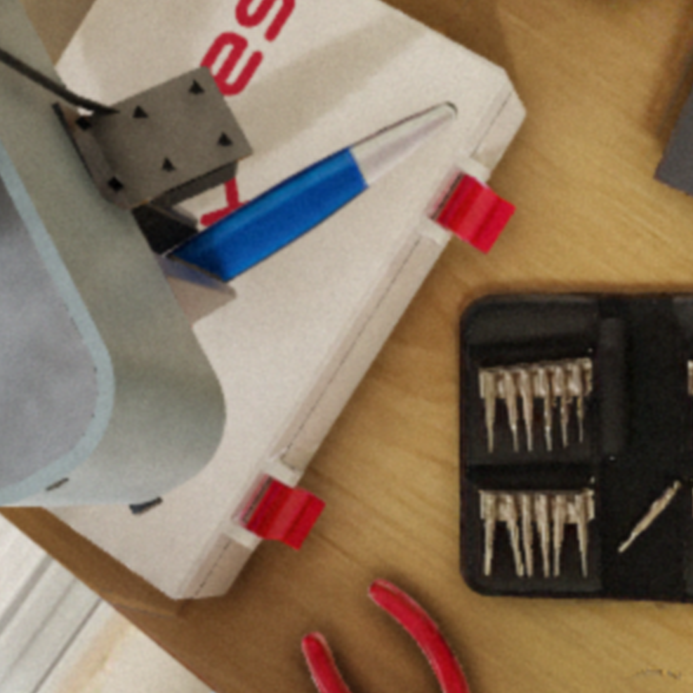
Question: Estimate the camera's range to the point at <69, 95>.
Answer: About 430mm.

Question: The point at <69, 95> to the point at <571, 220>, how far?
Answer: roughly 251mm

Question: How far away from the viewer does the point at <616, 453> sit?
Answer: Looks like 619mm.

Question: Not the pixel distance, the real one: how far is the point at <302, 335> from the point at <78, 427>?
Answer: Roughly 235mm.

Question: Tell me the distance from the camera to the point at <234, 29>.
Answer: The depth is 607mm.

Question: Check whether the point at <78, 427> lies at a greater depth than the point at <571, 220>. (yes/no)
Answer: no

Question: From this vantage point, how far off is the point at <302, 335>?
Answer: It's roughly 592mm from the lens.

